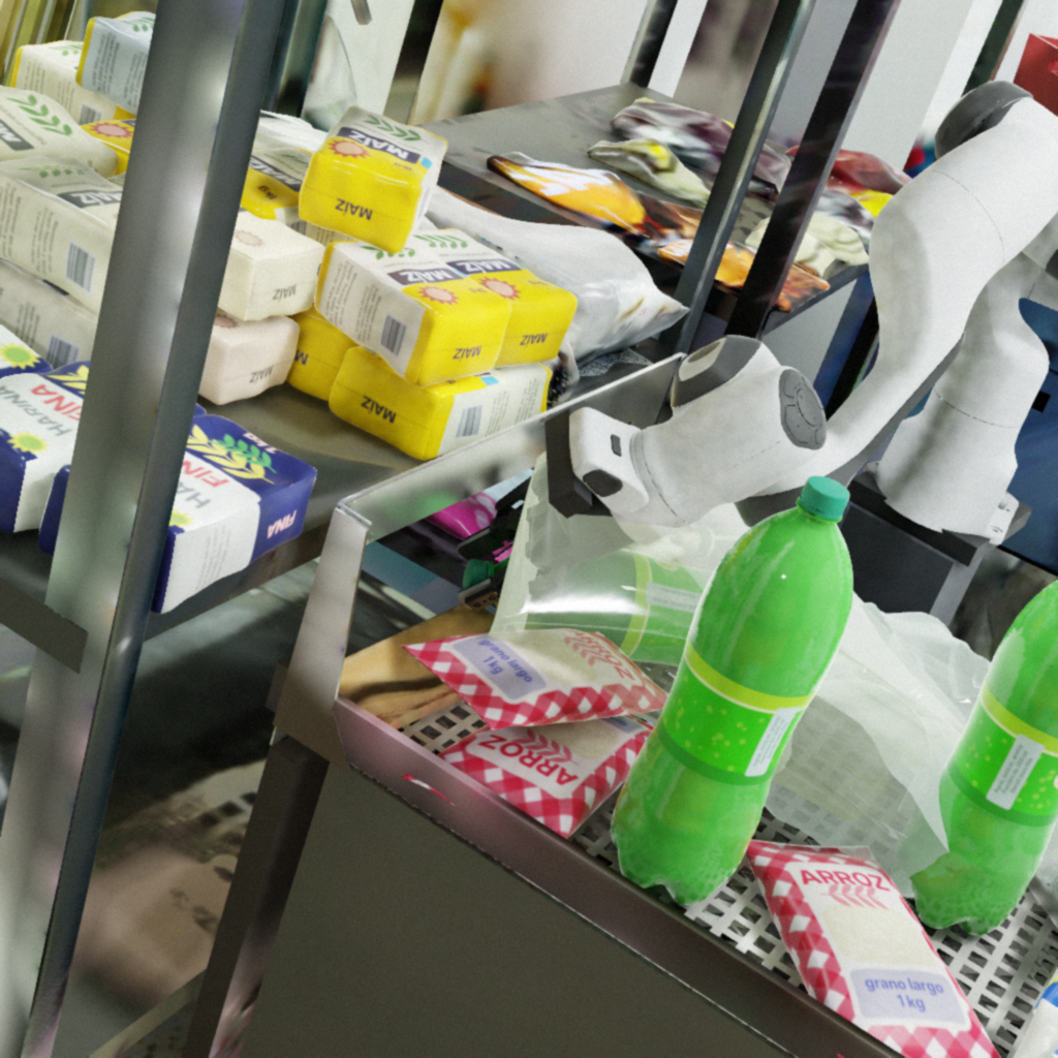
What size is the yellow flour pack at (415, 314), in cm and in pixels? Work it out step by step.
Physical size ≈ 16.9 cm
Opposite edges: (323, 258), (494, 363)
Apparent size = √((494 - 323)² + (363 - 258)²) = 201 px
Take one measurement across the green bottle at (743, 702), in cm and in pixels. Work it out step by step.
Physical size ≈ 9.1 cm
Opposite edges: (676, 674), (796, 725)
Apparent size = √((796 - 676)² + (725 - 674)²) = 130 px
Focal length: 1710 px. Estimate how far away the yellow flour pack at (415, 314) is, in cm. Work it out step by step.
Distance = focal length × physical size / apparent size = 1710 × 16.9 / 201 = 143.8 cm
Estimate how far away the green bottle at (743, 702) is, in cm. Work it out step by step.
Distance = focal length × physical size / apparent size = 1710 × 9.1 / 130 = 119.7 cm
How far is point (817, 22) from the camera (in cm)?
314.2
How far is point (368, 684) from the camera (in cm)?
137.7
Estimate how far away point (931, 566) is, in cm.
200.4
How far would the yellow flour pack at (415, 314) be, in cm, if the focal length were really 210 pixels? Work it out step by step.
Distance = focal length × physical size / apparent size = 210 × 16.9 / 201 = 17.7 cm
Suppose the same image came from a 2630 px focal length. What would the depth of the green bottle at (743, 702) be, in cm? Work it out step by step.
Distance = focal length × physical size / apparent size = 2630 × 9.1 / 130 = 184.1 cm
